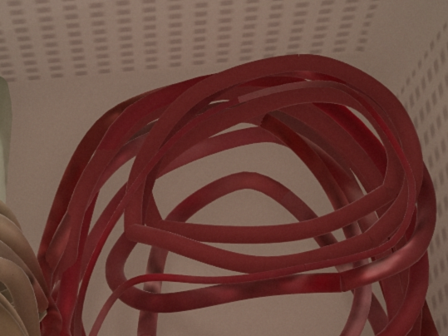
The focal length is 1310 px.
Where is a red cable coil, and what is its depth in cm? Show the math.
Pixel: (270, 82)
Edge pixels: (47, 217), (436, 217)
Apparent size = 436 - 47 = 389 px
Real size ≈ 13.8 cm
Distance from the camera = focal length × real size / apparent size = 1310 × 13.8 / 389 = 46.5 cm
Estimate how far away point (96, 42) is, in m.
0.485
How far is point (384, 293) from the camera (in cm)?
46.0
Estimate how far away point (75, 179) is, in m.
0.485
